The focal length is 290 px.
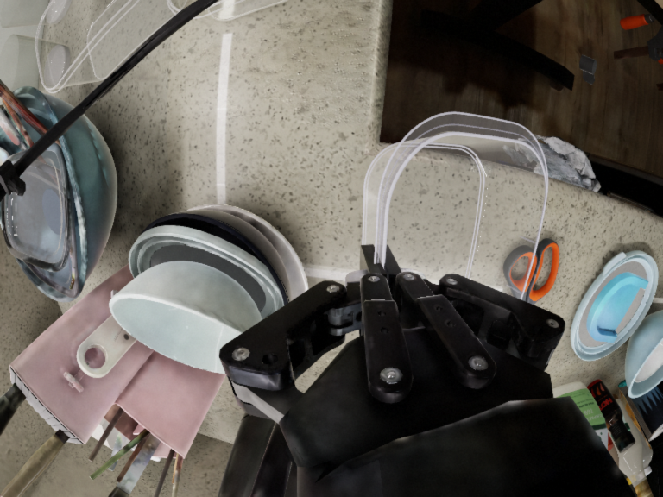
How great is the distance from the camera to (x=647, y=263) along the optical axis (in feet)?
0.766

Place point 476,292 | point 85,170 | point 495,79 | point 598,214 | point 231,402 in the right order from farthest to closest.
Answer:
point 495,79
point 231,402
point 598,214
point 85,170
point 476,292

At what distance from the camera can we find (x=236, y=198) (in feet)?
0.929

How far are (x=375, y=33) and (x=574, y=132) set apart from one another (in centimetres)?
127.1

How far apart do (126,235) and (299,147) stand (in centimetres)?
26.6

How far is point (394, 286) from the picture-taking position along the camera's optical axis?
12.9 centimetres

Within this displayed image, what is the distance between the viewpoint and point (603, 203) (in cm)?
23.1

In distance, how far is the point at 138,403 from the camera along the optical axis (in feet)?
0.720

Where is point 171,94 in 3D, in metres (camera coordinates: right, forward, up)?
(-0.169, 0.242, 0.162)

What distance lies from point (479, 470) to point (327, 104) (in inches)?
10.38

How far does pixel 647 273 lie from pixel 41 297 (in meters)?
1.080

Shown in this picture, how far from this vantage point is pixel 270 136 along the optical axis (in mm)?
254

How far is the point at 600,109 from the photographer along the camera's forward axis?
802 millimetres

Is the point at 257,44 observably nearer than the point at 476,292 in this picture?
No

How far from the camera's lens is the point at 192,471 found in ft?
1.409

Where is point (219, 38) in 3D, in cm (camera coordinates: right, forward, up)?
(-10.9, 21.6, 20.5)

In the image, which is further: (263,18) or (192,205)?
(192,205)
